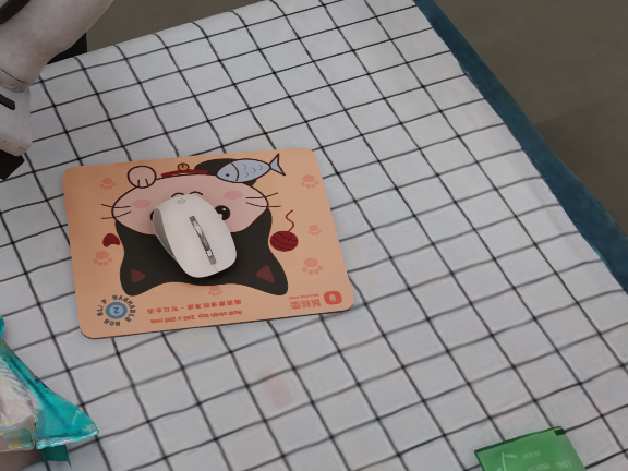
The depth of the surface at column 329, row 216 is 1.34 m.
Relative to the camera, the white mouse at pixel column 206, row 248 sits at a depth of 1.27 m.
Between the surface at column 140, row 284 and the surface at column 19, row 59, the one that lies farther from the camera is the surface at column 140, row 284.
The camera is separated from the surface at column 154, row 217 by 1.30 m.
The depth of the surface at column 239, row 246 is 1.30 m.
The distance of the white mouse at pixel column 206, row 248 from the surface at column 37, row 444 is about 0.26 m.
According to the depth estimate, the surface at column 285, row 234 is 1.32 m from the camera.
